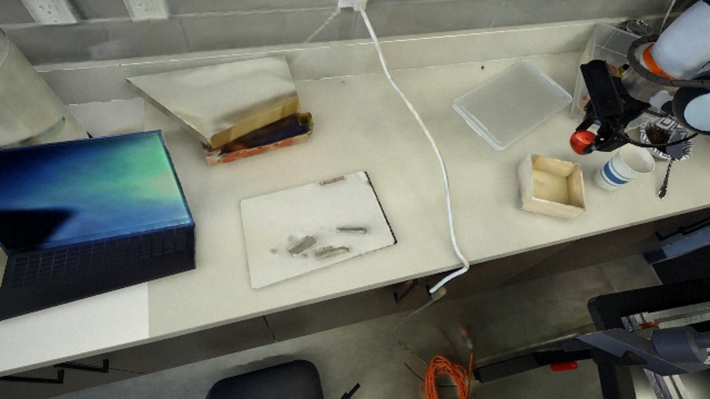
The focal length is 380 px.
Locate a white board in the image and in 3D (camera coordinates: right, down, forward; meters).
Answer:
(274,263), at (-0.170, 0.135, 0.813)

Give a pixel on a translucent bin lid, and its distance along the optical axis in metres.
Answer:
[500,114], 1.088 metres

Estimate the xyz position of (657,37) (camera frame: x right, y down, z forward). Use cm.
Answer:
(53.1, -28.5, 67.5)

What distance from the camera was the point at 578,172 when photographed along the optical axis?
96.1cm

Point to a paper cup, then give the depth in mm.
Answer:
[625, 171], 923 mm

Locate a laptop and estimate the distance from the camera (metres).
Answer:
(92,222), 0.759 metres

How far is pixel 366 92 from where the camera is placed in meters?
1.072

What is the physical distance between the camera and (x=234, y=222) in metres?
0.852

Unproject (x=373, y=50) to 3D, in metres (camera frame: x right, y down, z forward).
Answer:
(0.049, -0.400, 1.031)

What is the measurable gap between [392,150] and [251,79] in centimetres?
38.6

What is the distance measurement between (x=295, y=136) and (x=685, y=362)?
0.783 m

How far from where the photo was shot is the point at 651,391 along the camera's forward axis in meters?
0.797

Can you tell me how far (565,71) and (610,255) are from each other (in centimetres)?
84.4

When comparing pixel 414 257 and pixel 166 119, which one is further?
pixel 166 119

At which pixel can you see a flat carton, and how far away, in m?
[259,95], 0.893 m

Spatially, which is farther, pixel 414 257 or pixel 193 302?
pixel 414 257

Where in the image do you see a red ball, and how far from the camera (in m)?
(577, 146), 0.869 m

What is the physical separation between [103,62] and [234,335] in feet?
2.536

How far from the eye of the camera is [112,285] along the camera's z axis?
0.748m

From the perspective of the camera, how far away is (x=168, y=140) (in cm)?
92.7

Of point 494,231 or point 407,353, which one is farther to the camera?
point 407,353

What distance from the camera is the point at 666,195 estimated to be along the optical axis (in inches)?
40.62

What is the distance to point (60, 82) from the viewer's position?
87.7cm
